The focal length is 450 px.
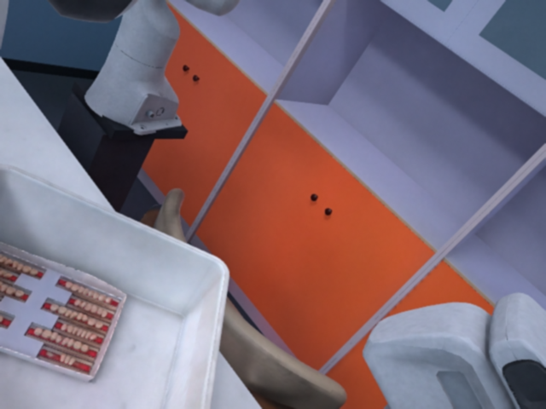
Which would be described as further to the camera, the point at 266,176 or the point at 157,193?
the point at 157,193

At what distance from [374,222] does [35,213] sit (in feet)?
3.57

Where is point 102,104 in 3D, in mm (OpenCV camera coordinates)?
(-350, -206, 923)

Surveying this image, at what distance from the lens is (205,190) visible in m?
1.91

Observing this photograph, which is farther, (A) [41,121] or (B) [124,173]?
(B) [124,173]

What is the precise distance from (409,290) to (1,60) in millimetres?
1232

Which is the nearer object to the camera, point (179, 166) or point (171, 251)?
point (171, 251)

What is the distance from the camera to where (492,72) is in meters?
1.21

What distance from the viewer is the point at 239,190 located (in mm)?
1792

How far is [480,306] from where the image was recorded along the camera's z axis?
4.263 feet

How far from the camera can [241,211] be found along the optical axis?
70.86 inches

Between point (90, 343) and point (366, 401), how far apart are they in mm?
1258

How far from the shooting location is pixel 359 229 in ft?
4.92

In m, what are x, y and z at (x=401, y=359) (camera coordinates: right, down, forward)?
(0.077, 0.093, 0.268)

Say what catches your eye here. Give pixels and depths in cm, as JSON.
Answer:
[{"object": "orange cabinet doors", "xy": [270, 244], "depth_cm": 173.2}]

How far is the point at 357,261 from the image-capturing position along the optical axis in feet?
4.98

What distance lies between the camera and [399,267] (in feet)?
4.70

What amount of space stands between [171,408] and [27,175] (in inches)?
13.39
